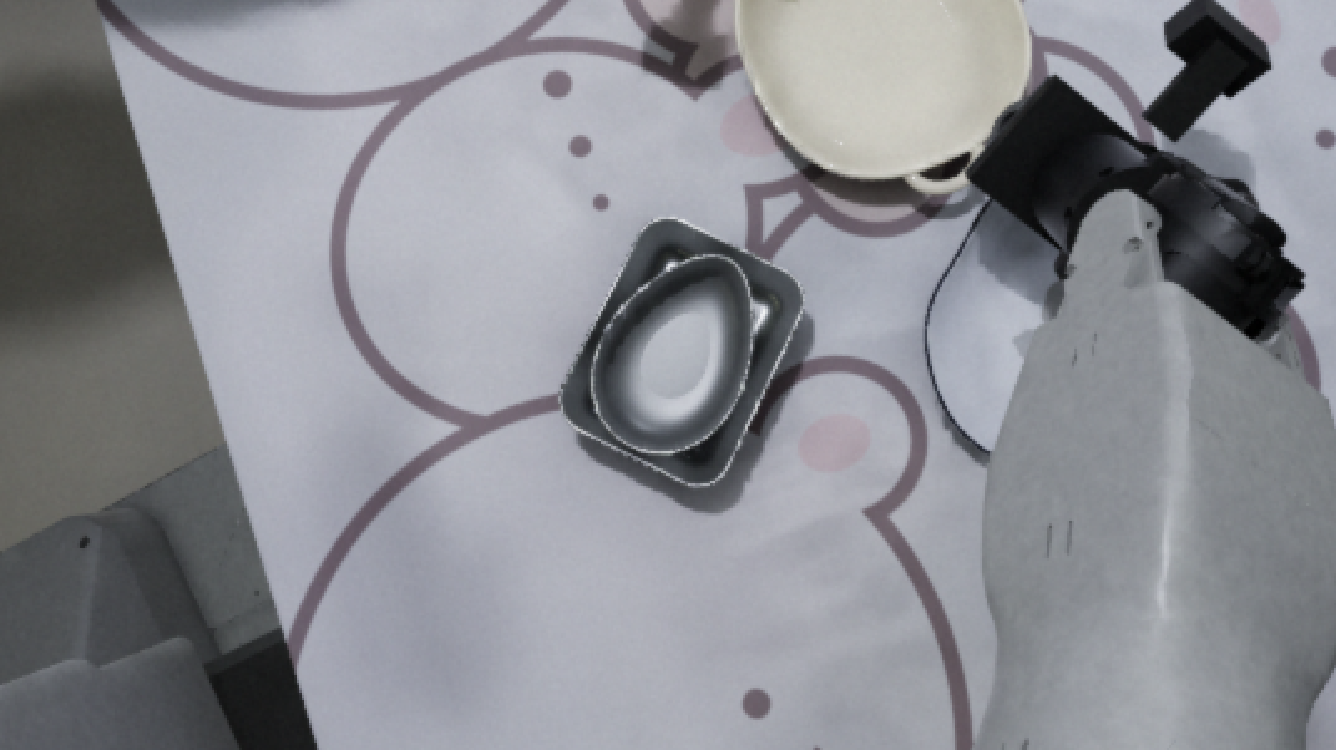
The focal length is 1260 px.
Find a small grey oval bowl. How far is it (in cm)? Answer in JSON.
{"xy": [661, 362], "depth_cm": 73.6}
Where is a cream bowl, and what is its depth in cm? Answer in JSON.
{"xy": [838, 21], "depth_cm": 79.2}
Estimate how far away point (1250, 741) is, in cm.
35.9
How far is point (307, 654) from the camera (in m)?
0.738
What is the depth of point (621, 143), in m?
0.786
